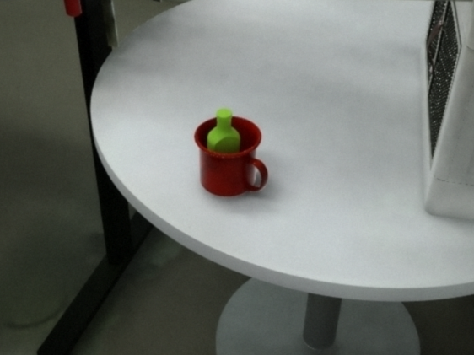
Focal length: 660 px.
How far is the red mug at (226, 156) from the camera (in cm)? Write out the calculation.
Real span ≈ 8.0 cm
Edge pixels: (199, 160), (256, 152)
Apparent span = sqrt((256 - 199)^2 + (160 - 152)^2) = 58 px
Distance = focal length * real span / apparent span = 660 * 8.0 / 58 = 91.0 cm
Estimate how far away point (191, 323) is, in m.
1.622
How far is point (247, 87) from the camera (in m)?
1.165
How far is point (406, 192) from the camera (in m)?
0.973
